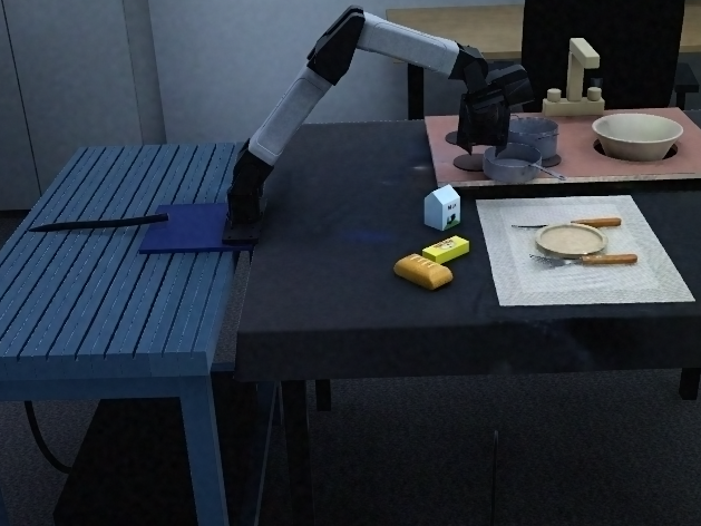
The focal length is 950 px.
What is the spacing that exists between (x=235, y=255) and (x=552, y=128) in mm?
738

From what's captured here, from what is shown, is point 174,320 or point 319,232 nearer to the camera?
point 174,320

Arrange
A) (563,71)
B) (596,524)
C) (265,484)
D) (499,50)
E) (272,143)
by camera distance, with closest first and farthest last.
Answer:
(272,143) → (596,524) → (265,484) → (563,71) → (499,50)

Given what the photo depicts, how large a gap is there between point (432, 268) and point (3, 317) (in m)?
0.720

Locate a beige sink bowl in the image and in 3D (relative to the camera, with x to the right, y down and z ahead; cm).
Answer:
(621, 140), at (55.6, -25.1, 194.2)

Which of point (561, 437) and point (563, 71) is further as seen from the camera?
point (563, 71)

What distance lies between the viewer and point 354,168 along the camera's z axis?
209.7 centimetres

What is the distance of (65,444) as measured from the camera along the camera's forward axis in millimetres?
2588

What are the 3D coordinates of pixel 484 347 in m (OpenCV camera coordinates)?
(0.211, 0.133, 1.496)

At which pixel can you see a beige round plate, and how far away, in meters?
(591, 244), 1.698 meters

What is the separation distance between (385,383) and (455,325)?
1328mm

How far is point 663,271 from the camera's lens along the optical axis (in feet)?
5.294

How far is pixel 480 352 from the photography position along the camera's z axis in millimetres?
1498

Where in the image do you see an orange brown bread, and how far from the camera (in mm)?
(417, 266), 1603 mm

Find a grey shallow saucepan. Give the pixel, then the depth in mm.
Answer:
(507, 163), 1959 mm

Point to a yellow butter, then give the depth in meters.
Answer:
[439, 250], 1.673 meters

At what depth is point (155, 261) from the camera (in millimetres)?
1739

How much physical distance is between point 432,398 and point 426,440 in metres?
0.197

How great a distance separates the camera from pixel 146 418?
2215 mm

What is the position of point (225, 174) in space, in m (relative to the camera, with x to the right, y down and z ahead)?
(-0.279, -0.198, 2.115)

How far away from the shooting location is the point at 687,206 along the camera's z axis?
1.851 m

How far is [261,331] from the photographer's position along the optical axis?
149.2 cm
